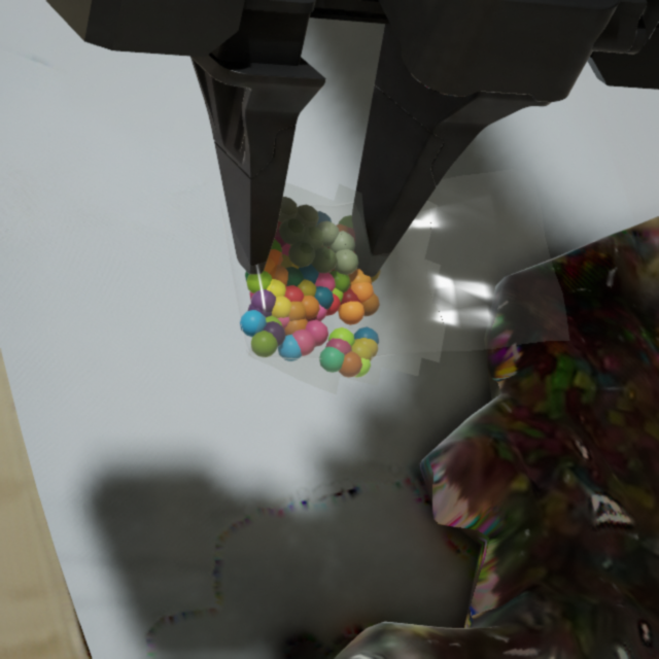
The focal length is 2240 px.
**Range to the point at (605, 426), in centimeters? Digits only.**
87.0

**I'd like to know the distance between the point at (487, 652) and the point at (492, 18). Measure in centimeters. Digits only.**
31.6

**What is the Euclidean distance between the point at (85, 645) and the point at (647, 390), in centimeters? Digits only.**
35.3

**What is the distance between the camera and the point at (492, 18), in centimeters? Digits only.**
54.0

**Give me the range from the camera to the point at (85, 645). Measure in centimeters. Digits only.**
59.6

**At what distance from the camera does the point at (487, 652) appear, in centimeters? Digits only.**
79.2

